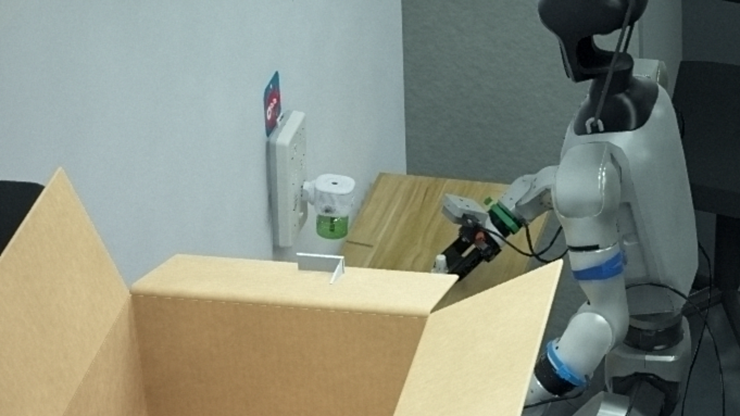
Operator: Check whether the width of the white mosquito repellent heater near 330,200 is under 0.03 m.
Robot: Nope.
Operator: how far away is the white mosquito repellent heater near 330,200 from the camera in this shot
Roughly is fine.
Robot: The camera's distance to the white mosquito repellent heater near 330,200 comes out to 3.2 m.
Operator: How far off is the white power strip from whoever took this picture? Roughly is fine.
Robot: The camera's distance to the white power strip comes out to 3.1 m.
